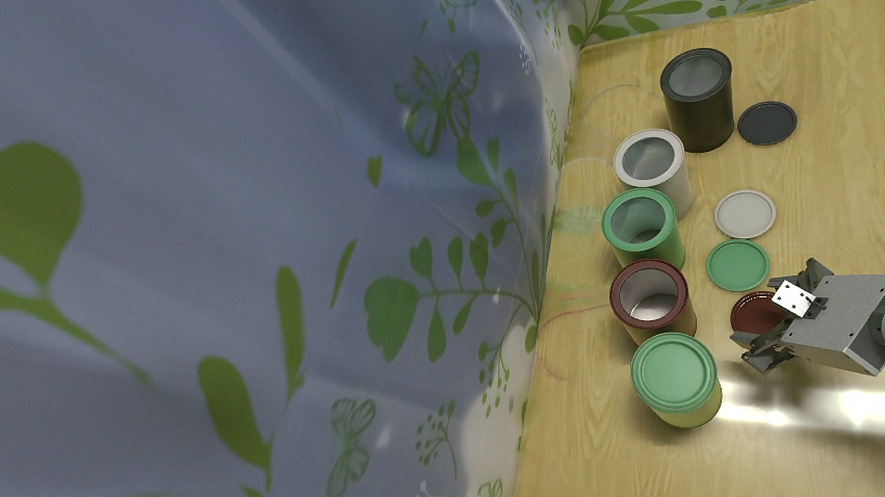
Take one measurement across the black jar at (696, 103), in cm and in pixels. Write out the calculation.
Actual span ≈ 16.8 cm
Endpoints: (694, 48), (698, 152)
Apparent span = √((698 - 694)² + (152 - 48)²) = 104 px
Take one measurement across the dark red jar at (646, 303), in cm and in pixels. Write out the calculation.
Actual span ≈ 9.9 cm
Endpoints: (613, 312), (688, 292)
Apparent span = √((688 - 613)² + (312 - 292)²) = 78 px
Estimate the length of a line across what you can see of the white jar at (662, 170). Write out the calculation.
Actual span ≈ 13.1 cm
Endpoints: (619, 145), (690, 187)
Apparent span = √((690 - 619)² + (187 - 145)²) = 82 px
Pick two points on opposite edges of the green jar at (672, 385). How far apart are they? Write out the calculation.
Actual span ≈ 10.2 cm
Endpoints: (651, 407), (709, 349)
Apparent span = √((709 - 651)² + (407 - 349)²) = 82 px
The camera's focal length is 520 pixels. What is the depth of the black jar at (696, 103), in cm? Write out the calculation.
Distance from the camera = focal length · actual span / apparent span = 520 · 16.8 / 104 = 84.0 cm
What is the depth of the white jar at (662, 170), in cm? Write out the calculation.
Distance from the camera = focal length · actual span / apparent span = 520 · 13.1 / 82 = 83.1 cm
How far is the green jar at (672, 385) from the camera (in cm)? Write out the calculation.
Distance from the camera = focal length · actual span / apparent span = 520 · 10.2 / 82 = 64.7 cm
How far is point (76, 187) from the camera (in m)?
0.268
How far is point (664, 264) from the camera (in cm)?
71.4
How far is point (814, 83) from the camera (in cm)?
86.2
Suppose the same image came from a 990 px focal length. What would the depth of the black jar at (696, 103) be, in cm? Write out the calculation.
Distance from the camera = focal length · actual span / apparent span = 990 · 16.8 / 104 = 159.9 cm
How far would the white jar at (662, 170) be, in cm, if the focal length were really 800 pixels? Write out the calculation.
Distance from the camera = focal length · actual span / apparent span = 800 · 13.1 / 82 = 127.8 cm
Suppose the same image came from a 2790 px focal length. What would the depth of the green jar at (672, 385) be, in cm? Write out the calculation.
Distance from the camera = focal length · actual span / apparent span = 2790 · 10.2 / 82 = 347.0 cm
